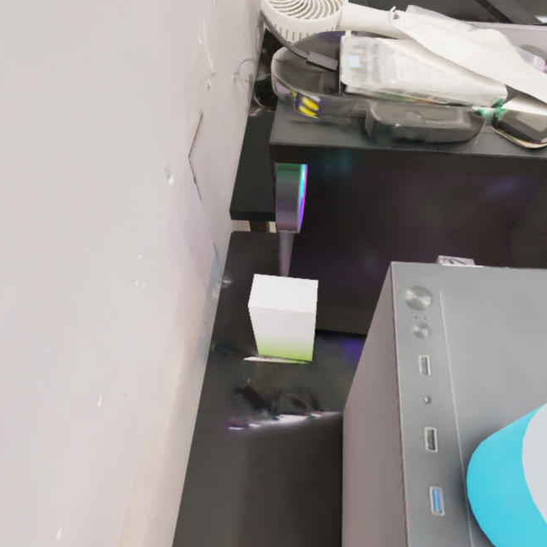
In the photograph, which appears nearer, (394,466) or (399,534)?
(399,534)

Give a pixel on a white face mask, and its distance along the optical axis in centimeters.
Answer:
[477, 53], 42.3 centimeters

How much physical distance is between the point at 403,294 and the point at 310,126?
21.6 cm

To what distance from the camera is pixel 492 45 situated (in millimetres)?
435

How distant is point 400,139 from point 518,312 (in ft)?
0.64

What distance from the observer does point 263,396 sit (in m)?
0.74

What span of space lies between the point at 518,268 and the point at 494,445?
15.2 centimetres

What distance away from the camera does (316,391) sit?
0.74m

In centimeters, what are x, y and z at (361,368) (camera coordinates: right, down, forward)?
(9.8, 10.6, 48.4)

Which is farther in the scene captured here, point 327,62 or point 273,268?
point 273,268

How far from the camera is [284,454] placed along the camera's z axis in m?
0.69

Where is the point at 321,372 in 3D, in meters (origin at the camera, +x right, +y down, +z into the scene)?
(0.083, 0.173, 0.756)

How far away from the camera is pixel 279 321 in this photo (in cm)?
64.7

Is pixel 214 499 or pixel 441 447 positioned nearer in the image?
pixel 441 447

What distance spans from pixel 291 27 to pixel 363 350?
0.38m

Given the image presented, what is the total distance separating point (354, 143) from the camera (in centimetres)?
42.5

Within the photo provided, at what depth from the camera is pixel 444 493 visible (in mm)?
245

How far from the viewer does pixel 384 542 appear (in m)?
0.30
